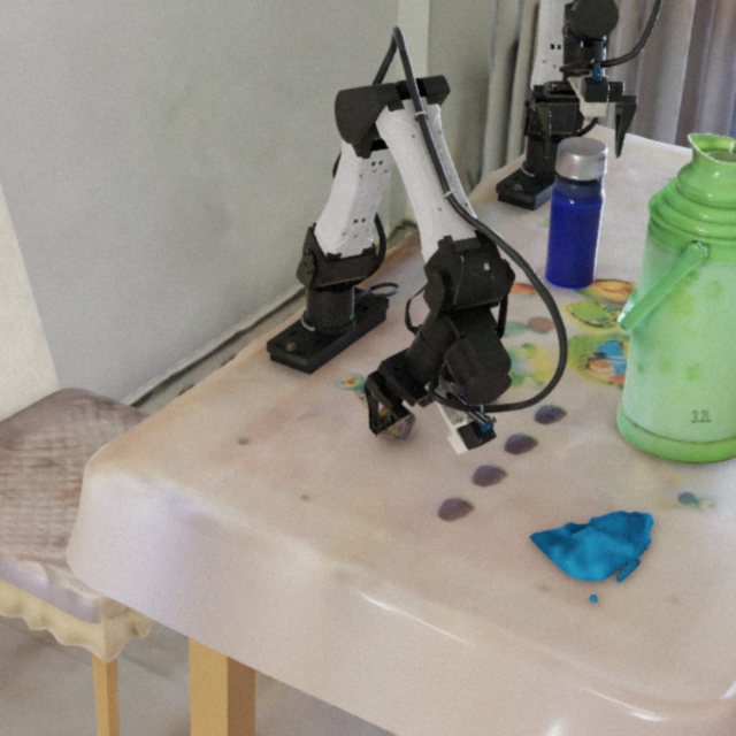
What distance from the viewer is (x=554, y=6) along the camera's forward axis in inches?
105.75

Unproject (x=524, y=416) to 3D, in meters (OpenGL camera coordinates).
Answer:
(0.195, -0.061, -2.255)

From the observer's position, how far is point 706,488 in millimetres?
2133

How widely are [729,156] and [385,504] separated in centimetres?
56.0

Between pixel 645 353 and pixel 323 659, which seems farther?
pixel 645 353

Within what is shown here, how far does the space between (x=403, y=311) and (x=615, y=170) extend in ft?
1.96

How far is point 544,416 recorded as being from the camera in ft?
7.40

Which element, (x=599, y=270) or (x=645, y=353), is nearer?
(x=645, y=353)

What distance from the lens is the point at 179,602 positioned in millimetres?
2065

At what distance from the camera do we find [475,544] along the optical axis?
6.629ft

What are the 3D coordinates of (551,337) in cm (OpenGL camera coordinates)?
(24.5, 4.1, -242.9)

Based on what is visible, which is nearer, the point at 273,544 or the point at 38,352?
the point at 273,544

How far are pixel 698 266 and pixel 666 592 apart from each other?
37.3cm

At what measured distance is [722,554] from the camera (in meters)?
2.02

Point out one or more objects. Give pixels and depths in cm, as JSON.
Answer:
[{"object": "blue drink container", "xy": [572, 194], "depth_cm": 248.2}, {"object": "blue cloth", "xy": [590, 541], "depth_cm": 198.3}, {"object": "silver bottle cap", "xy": [572, 152], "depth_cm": 245.8}]

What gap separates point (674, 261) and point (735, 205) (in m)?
0.09

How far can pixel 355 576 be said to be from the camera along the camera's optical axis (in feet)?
6.41

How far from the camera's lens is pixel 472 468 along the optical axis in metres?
2.15
